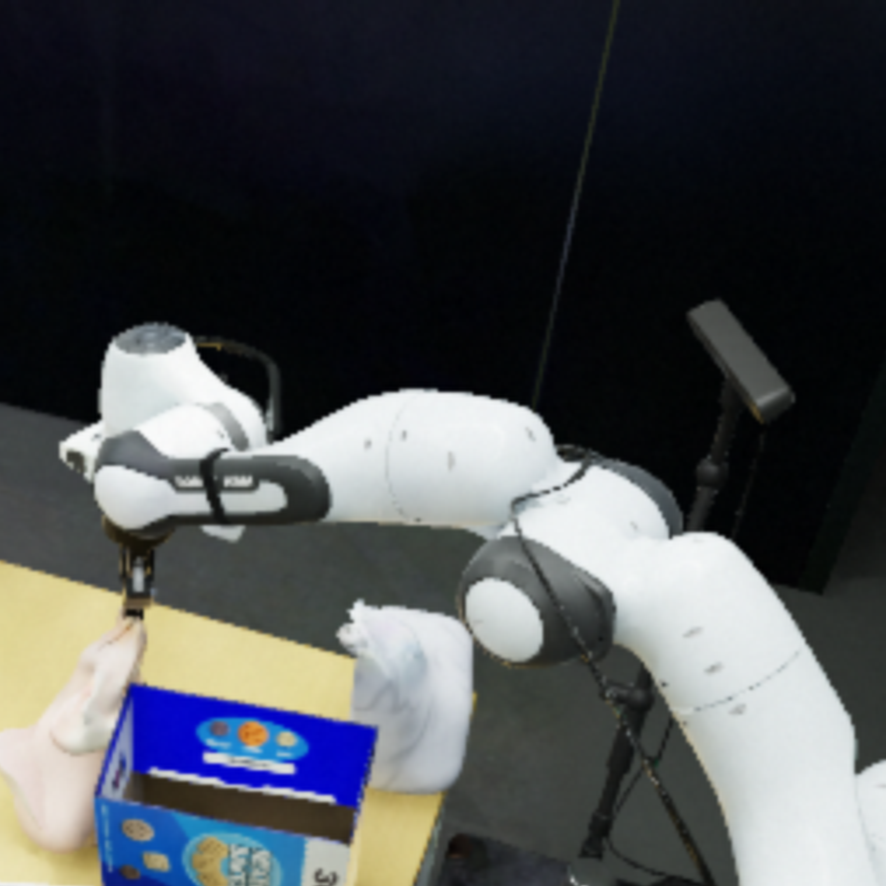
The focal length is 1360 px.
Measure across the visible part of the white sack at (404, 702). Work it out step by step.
Physical size ≈ 22.8 cm
Edge pixels: (404, 609), (404, 794)
Size in pixels = 794 - 609 = 185 px
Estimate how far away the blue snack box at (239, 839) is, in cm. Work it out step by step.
Physical size ≈ 25.0 cm
Edge pixels: (95, 812), (356, 861)
Size in pixels = sqrt((356 - 95)^2 + (861 - 812)^2) = 266 px
Depth = focal length * physical size / size in pixels = 1360 * 25.0 / 266 = 127.8 cm
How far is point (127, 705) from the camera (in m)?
1.37
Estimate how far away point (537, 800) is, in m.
2.60
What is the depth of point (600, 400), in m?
3.04
